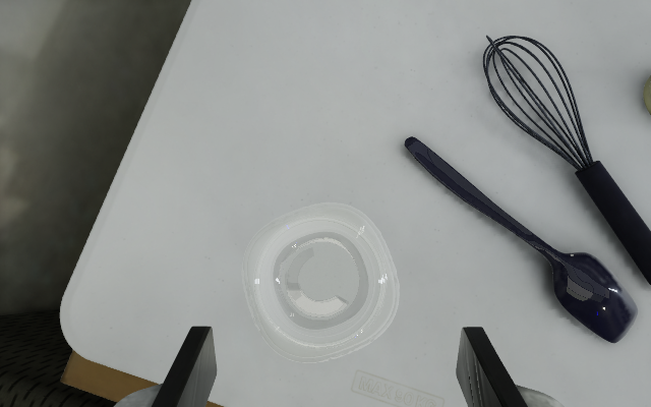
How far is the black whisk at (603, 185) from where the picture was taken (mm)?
334 mm
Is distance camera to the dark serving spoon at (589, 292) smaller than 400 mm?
yes
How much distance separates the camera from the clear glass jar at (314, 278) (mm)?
339 mm
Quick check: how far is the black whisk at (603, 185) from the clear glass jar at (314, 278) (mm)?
258 mm
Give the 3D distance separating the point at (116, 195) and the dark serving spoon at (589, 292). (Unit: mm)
411 mm
